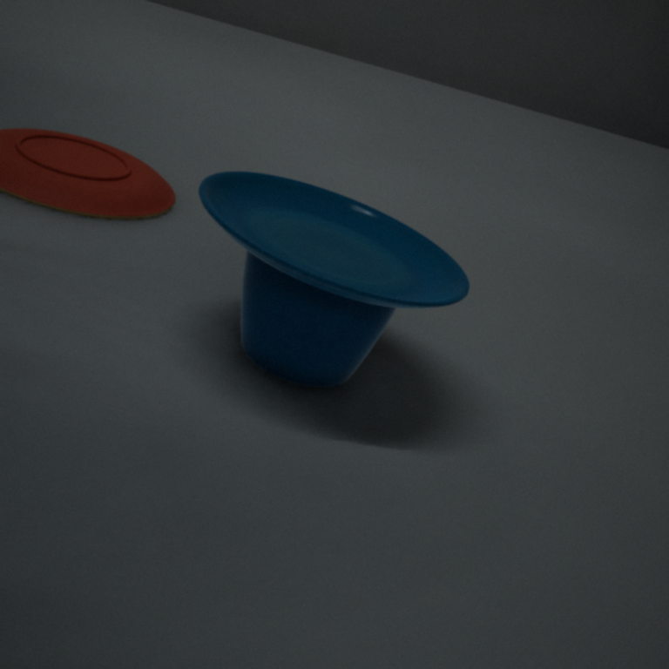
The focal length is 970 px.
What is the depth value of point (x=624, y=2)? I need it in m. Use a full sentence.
Relative to the camera, point (x=624, y=2) sits at a depth of 1.055 meters.
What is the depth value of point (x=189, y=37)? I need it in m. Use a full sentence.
Relative to the camera, point (x=189, y=37) sits at a depth of 0.843 meters.
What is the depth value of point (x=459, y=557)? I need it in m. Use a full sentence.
Relative to the camera, point (x=459, y=557) sits at a depth of 0.276 meters.
